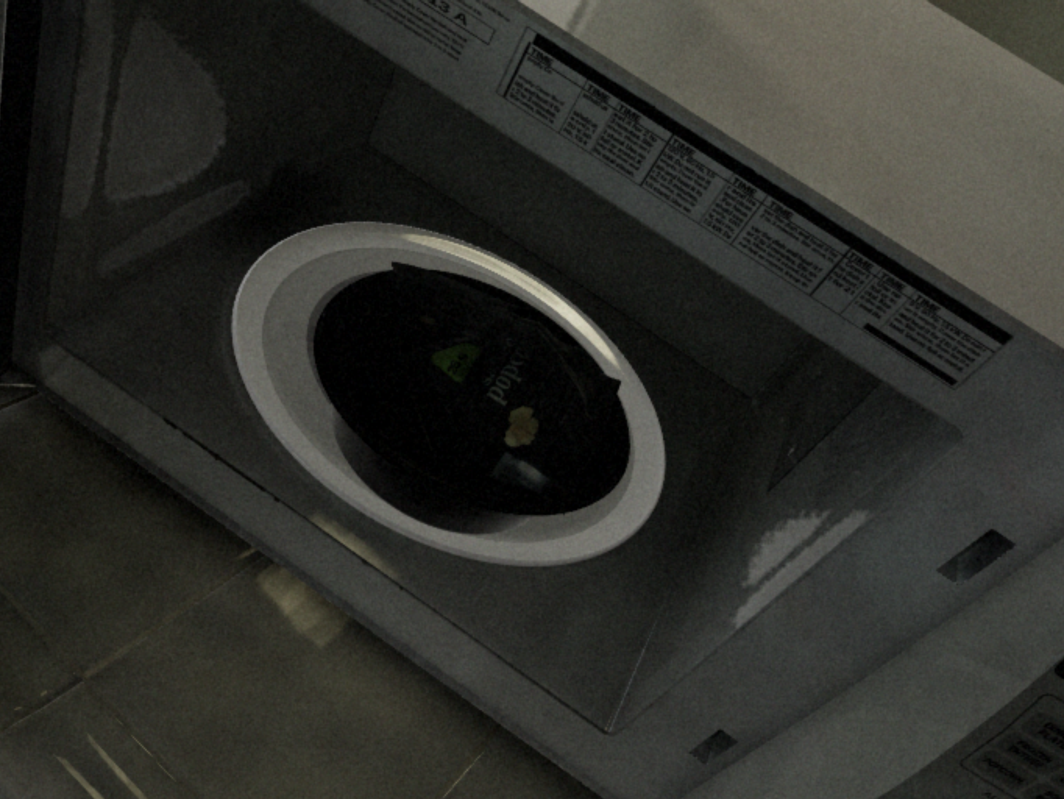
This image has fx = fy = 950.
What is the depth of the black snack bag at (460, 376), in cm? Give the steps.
True span ≈ 14.1 cm
Edge pixels: (345, 326), (602, 437)
Span in the image = √((602 − 345)² + (437 − 326)²) = 280 px
Distance from the camera = focal length × true span / span in the image = 950 × 14.1 / 280 = 47.8 cm
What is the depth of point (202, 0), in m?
0.436
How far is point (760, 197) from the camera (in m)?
0.286
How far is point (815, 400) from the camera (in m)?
0.522
